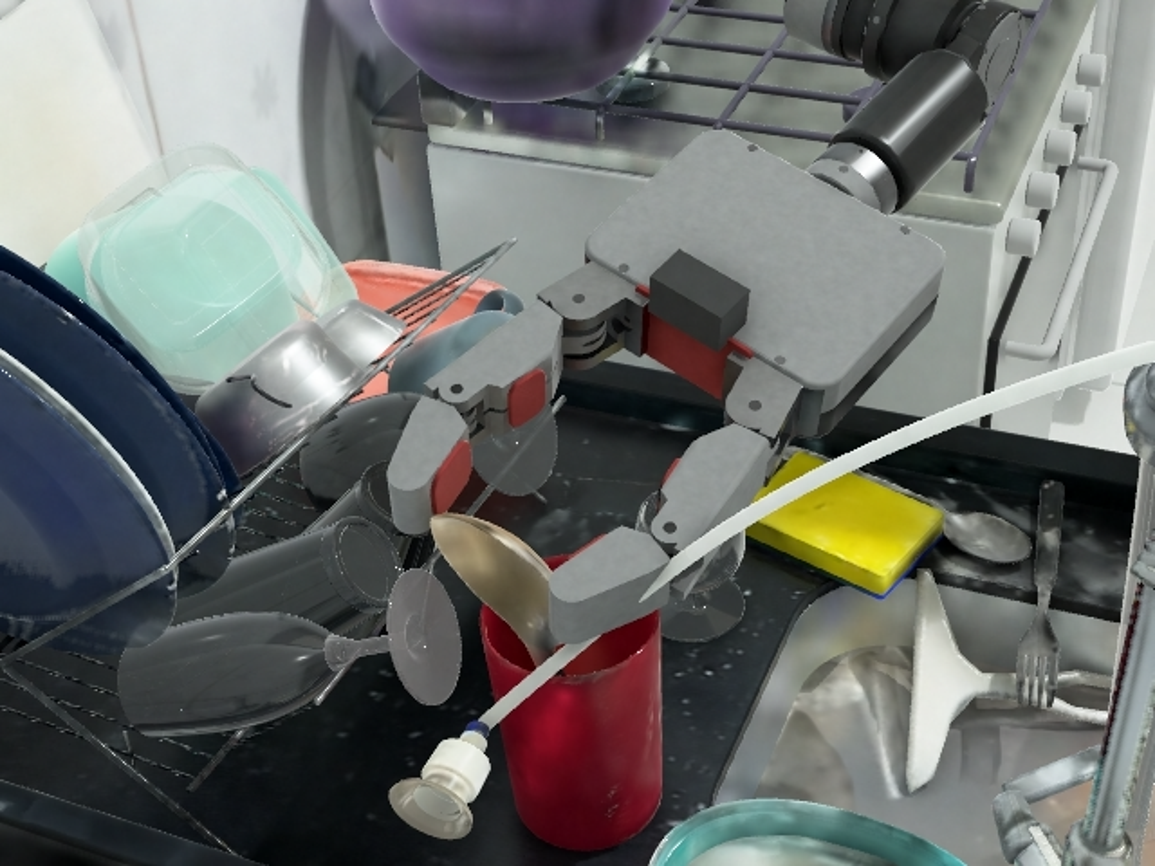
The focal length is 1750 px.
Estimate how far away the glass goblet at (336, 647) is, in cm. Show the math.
Real size ≈ 17.2 cm
Edges: (117, 675), (459, 632)
Size in pixels = sqrt((459 - 117)^2 + (675 - 632)^2) = 345 px
Depth = focal length * real size / size in pixels = 1750 * 17.2 / 345 = 87.2 cm
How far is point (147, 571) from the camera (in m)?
0.796
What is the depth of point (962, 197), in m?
1.433
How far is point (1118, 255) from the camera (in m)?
2.220
